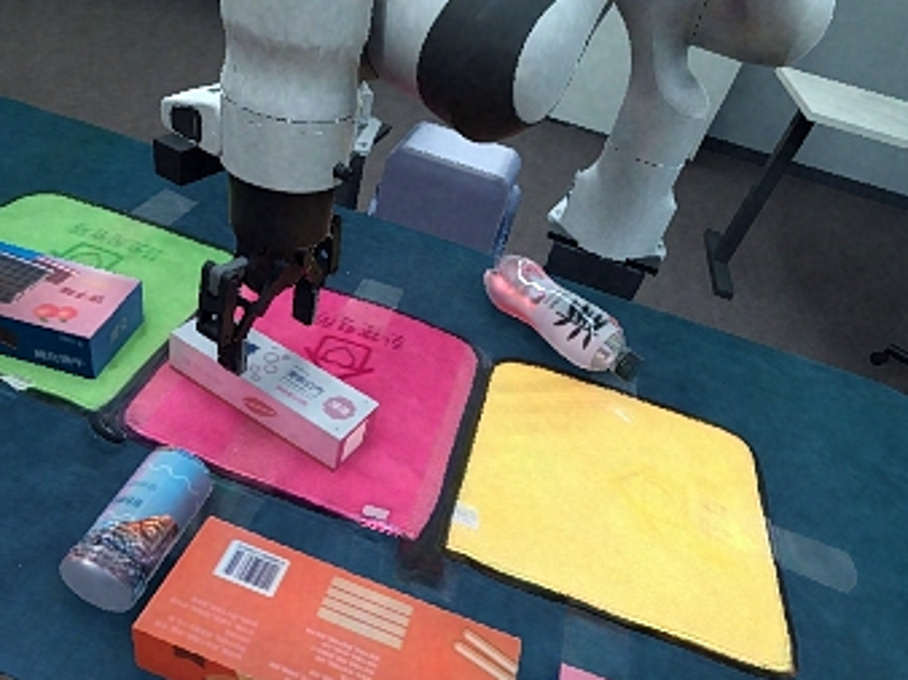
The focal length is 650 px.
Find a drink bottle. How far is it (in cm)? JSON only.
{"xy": [565, 318], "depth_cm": 72.5}
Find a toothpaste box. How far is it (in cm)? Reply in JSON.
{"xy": [291, 396], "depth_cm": 55.1}
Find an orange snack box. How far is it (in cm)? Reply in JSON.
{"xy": [353, 667], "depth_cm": 38.6}
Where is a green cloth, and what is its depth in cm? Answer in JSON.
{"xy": [95, 232], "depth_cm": 75.4}
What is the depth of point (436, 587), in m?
0.497
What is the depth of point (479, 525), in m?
0.545
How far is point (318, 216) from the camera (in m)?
0.451
